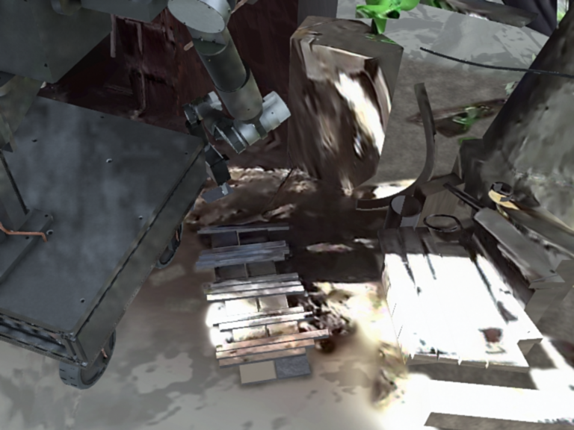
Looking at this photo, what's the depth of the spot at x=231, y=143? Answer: 3.6 feet
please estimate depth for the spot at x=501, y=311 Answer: 4.5 feet
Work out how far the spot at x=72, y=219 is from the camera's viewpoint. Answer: 3.7 feet
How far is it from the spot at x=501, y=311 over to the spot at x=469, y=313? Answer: 0.3 feet
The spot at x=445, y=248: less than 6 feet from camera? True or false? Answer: true
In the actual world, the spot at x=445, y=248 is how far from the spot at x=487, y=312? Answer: 0.7 feet
